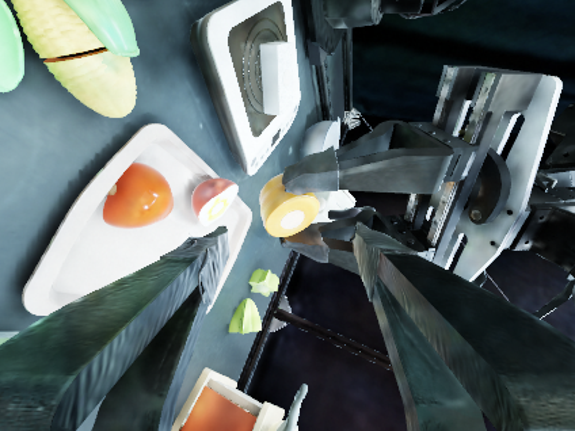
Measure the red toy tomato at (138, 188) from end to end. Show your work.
Actual span ≈ 4.9 cm
Edges: (138, 162), (138, 227)
Span in pixels = 227 − 162 = 65 px
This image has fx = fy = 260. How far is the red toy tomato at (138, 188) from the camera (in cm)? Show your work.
Distance = focal length × actual span ÷ span in pixels = 260 × 4.9 ÷ 65 = 19.6 cm
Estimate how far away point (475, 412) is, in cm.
6.7
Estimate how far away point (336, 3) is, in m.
0.37
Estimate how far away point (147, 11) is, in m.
0.19
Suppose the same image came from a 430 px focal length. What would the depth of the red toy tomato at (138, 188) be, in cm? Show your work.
Distance = focal length × actual span ÷ span in pixels = 430 × 4.9 ÷ 65 = 32.4 cm
